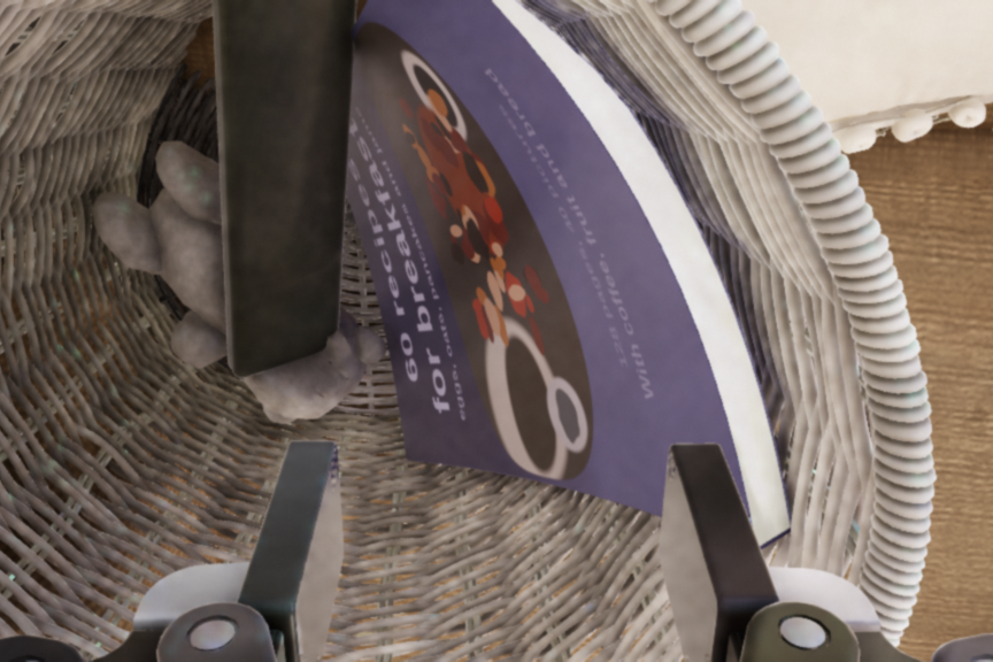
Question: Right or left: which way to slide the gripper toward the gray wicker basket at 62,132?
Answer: left

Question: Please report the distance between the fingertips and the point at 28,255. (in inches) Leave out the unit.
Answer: 10.6

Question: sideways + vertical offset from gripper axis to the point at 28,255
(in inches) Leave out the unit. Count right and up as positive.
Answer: -6.4, -1.8

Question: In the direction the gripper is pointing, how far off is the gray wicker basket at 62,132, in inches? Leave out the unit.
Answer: 8.9

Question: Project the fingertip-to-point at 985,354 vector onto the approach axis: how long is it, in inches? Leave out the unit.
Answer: 10.6

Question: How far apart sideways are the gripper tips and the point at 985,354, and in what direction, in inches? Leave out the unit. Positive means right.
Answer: 8.3

